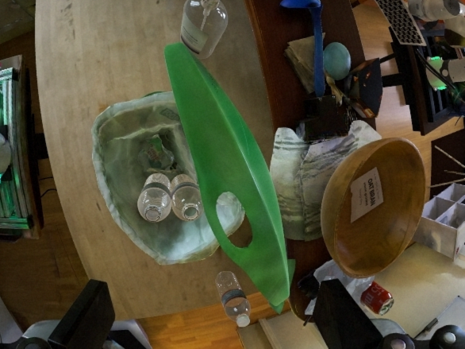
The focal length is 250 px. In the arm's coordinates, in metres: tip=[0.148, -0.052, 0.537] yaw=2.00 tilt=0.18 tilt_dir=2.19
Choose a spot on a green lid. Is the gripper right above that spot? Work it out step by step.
Green lid: at (266, 261)
Where the gripper would land: (176, 158)
Gap right in the image ≈ 0.052 m
Gap up in the image ≈ -0.031 m
Image right, in the arm's axes = (cos(yaw), sin(yaw)) = (cos(2.00), sin(2.00)) = (-0.416, 0.909)
Image up, in the arm's axes = (-sin(yaw), cos(yaw)) = (-0.909, -0.416)
Move = gap right × image right + gap up × image up = 0.052 × (-0.416, 0.909) + (-0.031) × (-0.909, -0.416) = (0.007, 0.060) m
Target = tip + move = (0.148, -0.052) + (0.007, 0.060) = (0.155, 0.008) m
Length of the move = √(0.007² + 0.060²) = 0.060 m
Lined up (within 0.02 m)? 0.060 ≥ 0.02, so no
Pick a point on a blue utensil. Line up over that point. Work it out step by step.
Blue utensil: at (319, 79)
Where the gripper would land: (176, 158)
Gap right in the image ≈ 0.254 m
Gap up in the image ≈ 0.163 m
Image right, in the arm's axes = (cos(yaw), sin(yaw)) = (cos(2.00), sin(2.00)) = (-0.416, 0.909)
Image up, in the arm's axes = (-sin(yaw), cos(yaw)) = (-0.909, -0.416)
Move = gap right × image right + gap up × image up = 0.254 × (-0.416, 0.909) + 0.163 × (-0.909, -0.416) = (-0.254, 0.163) m
Target = tip + move = (0.148, -0.052) + (-0.254, 0.163) = (-0.106, 0.111) m
Length of the move = √((-0.254)² + 0.163²) = 0.302 m
Lined up before the move (within 0.02 m)? 0.302 ≥ 0.02, so no
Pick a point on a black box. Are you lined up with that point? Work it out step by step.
Black box: at (327, 128)
Where the gripper would land: (176, 158)
Gap right in the image ≈ 0.269 m
Gap up in the image ≈ 0.073 m
Image right, in the arm's axes = (cos(yaw), sin(yaw)) = (cos(2.00), sin(2.00)) = (-0.416, 0.909)
Image up, in the arm's axes = (-sin(yaw), cos(yaw)) = (-0.909, -0.416)
Move = gap right × image right + gap up × image up = 0.269 × (-0.416, 0.909) + 0.073 × (-0.909, -0.416) = (-0.178, 0.214) m
Target = tip + move = (0.148, -0.052) + (-0.178, 0.214) = (-0.030, 0.162) m
Length of the move = √((-0.178)² + 0.214²) = 0.278 m
Lined up (within 0.02 m)? 0.278 ≥ 0.02, so no
